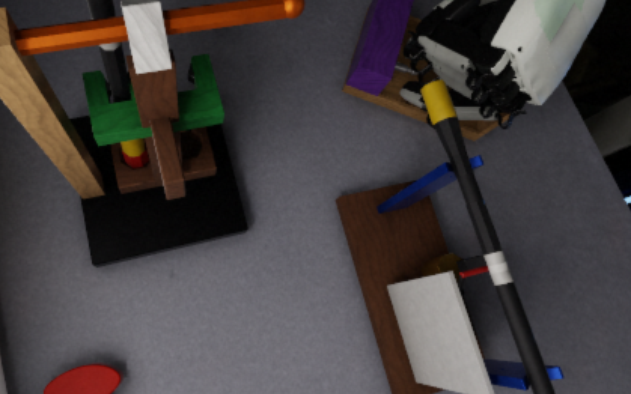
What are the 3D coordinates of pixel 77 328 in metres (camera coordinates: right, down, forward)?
(-0.191, 0.106, 0.364)

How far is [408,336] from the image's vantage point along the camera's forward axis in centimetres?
40.5

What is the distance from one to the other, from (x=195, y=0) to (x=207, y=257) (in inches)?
10.25

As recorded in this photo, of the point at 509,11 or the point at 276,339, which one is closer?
the point at 509,11

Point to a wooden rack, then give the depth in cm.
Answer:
(158, 100), 24.7 cm

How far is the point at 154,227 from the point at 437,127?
0.764 ft

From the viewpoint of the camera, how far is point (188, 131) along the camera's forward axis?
1.256 ft

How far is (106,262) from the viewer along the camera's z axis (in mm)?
367

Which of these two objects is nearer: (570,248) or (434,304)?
(434,304)

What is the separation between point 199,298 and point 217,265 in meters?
0.03

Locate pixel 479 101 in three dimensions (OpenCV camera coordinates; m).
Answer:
(0.120, -0.071, 0.371)

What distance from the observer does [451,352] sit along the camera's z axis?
1.138ft

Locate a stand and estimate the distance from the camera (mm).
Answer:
[435,330], 360 mm

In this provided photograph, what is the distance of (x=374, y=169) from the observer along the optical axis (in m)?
0.47

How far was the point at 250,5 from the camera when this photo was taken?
21.5 cm

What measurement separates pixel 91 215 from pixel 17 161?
87 millimetres

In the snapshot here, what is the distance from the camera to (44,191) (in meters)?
0.38

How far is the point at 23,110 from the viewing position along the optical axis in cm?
22.1
